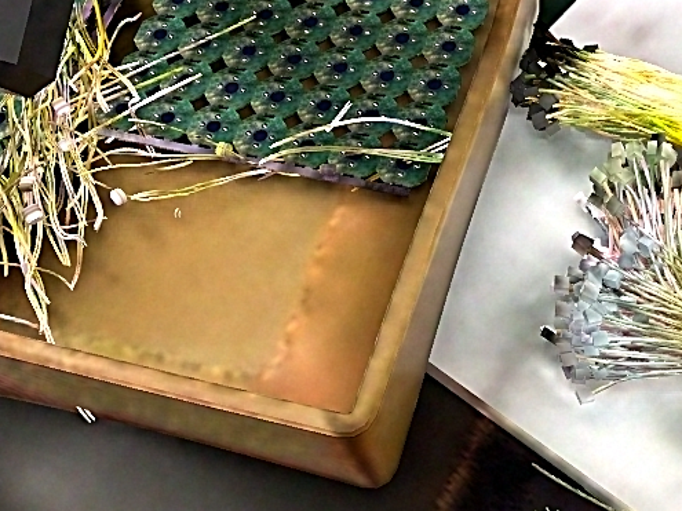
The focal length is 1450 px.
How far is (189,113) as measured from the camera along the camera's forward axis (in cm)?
54.3

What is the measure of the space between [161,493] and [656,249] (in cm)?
18.0

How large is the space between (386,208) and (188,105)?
0.285ft

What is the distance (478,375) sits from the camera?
0.480m

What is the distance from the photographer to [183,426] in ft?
1.552

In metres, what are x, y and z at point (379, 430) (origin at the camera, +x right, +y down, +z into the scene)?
(0.012, 0.052, 0.432)

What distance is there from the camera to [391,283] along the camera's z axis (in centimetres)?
50.1

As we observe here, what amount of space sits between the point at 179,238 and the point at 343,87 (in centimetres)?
8.2

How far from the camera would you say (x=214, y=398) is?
17.06 inches

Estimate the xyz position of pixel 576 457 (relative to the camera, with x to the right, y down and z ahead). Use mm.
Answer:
(75, 65, 459)

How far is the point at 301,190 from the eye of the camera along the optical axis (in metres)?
0.528

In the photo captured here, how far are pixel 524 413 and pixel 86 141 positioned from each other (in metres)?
0.196

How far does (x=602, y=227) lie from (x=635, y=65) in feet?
0.211

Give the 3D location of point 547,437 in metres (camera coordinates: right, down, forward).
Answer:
(0.066, 0.059, 0.464)

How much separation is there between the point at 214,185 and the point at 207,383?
0.360 feet

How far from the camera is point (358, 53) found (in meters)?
0.545

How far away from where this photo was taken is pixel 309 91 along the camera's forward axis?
1.770 feet

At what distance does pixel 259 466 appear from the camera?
482 millimetres
